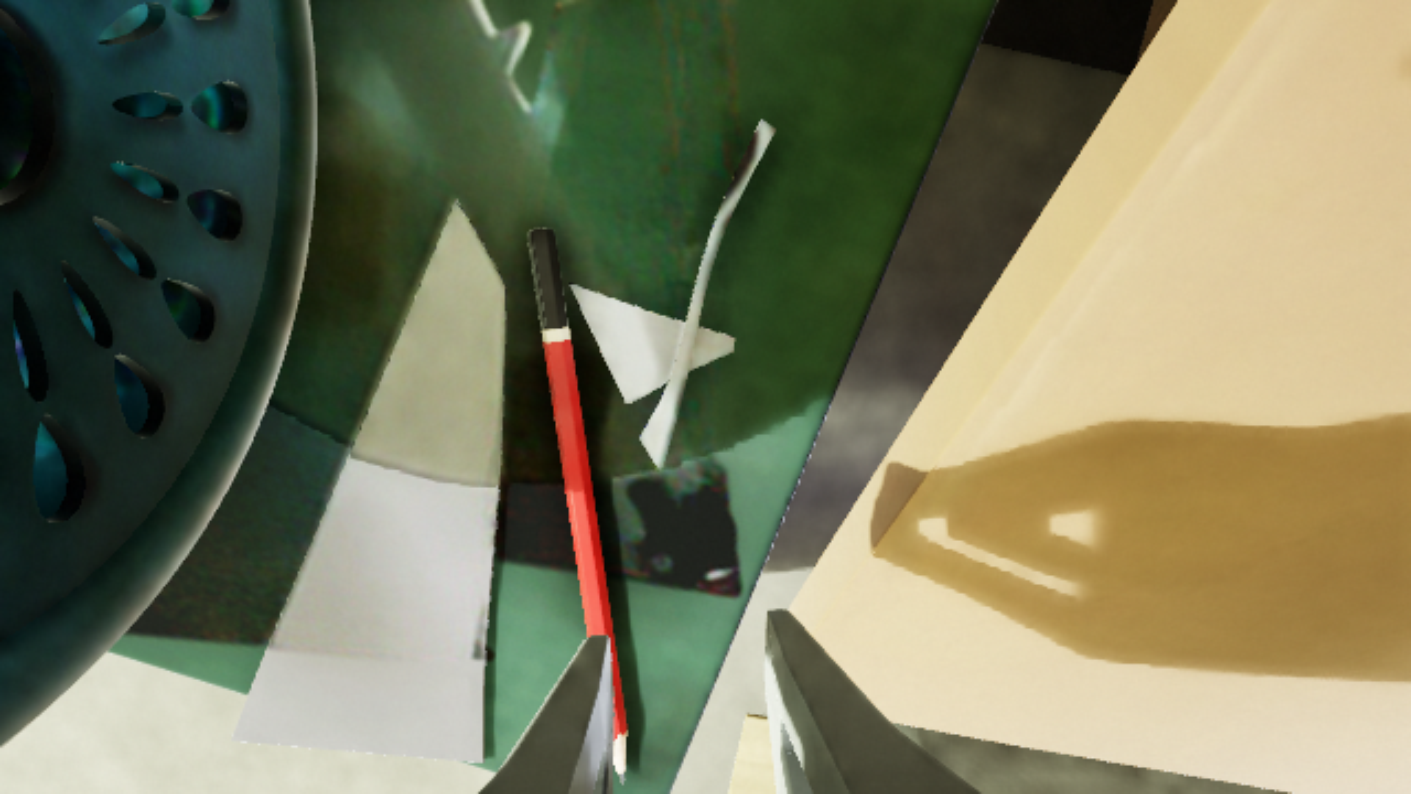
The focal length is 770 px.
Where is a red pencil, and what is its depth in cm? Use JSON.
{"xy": [583, 528], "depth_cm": 20.0}
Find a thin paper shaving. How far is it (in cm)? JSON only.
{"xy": [664, 415], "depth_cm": 19.8}
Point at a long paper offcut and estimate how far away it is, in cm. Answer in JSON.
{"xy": [342, 660], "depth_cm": 21.0}
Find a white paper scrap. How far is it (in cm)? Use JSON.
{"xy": [640, 334], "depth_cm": 19.6}
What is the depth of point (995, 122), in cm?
35.2
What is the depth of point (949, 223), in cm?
36.0
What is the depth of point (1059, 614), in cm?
16.7
